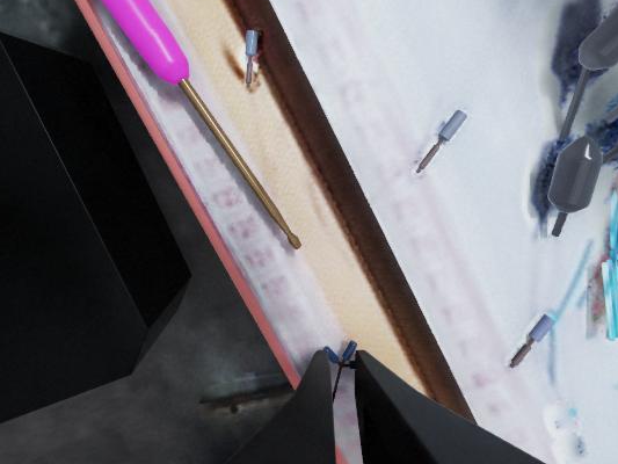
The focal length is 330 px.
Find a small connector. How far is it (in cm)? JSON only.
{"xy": [538, 330], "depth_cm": 8.4}
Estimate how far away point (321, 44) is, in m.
0.075
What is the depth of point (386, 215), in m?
0.081
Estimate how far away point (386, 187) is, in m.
0.080
